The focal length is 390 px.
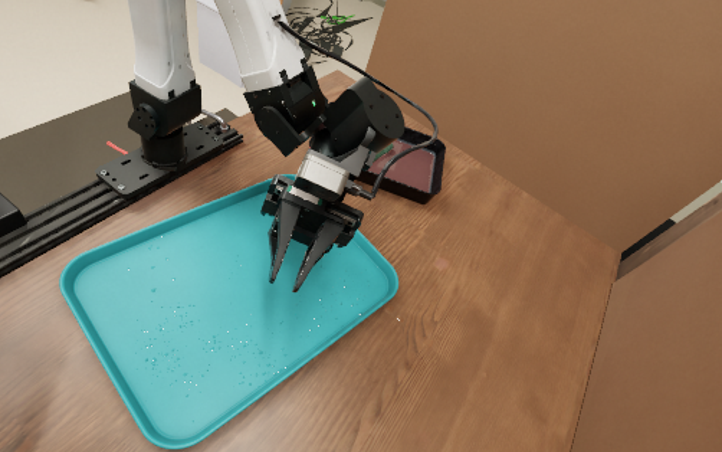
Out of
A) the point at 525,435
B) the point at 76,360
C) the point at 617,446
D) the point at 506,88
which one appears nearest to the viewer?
the point at 76,360

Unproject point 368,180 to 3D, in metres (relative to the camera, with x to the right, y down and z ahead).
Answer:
(0.014, -0.085, 0.764)

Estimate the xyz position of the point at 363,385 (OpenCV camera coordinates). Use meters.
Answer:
(0.002, 0.218, 0.523)

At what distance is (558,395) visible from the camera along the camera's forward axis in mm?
599

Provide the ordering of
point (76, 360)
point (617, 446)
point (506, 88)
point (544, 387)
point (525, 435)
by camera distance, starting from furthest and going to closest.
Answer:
point (506, 88)
point (544, 387)
point (525, 435)
point (617, 446)
point (76, 360)

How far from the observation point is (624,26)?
0.672 metres

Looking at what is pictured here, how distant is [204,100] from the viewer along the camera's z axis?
1950 mm

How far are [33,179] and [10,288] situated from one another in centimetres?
56.2

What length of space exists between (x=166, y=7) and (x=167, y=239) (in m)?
0.302

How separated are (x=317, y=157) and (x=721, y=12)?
0.667 meters

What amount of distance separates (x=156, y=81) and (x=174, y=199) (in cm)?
19.4

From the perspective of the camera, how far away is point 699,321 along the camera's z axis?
1.656ft

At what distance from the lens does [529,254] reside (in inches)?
30.90

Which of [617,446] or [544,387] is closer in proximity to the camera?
[617,446]

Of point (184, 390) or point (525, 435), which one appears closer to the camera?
point (184, 390)

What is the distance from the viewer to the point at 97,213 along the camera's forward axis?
55.6 centimetres

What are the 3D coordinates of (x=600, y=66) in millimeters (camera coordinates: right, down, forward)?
(417, -275, 717)

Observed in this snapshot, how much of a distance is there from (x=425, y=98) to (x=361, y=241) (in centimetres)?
43.9

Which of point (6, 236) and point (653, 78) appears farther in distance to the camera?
point (653, 78)

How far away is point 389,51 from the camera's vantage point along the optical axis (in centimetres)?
91.9

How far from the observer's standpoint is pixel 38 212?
533 millimetres

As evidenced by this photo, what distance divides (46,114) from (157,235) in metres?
1.519

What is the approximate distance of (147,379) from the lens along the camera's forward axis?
17.72 inches
